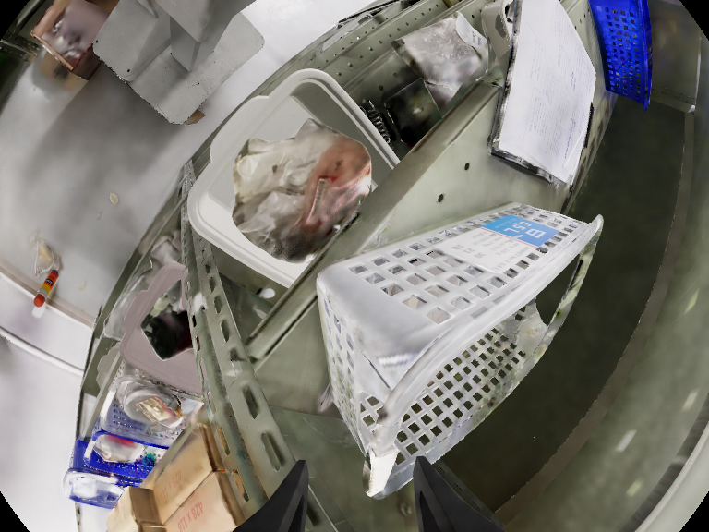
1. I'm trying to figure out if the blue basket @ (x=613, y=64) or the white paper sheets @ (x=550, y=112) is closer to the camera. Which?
the white paper sheets
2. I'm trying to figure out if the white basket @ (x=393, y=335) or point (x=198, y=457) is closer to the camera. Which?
the white basket @ (x=393, y=335)
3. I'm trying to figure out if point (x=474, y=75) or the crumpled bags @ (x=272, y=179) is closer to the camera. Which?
the crumpled bags @ (x=272, y=179)
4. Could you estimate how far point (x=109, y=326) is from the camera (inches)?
27.1 in
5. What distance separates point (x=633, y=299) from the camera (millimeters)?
319 mm
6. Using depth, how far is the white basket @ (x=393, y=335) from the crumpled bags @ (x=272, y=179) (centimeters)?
29.4 cm
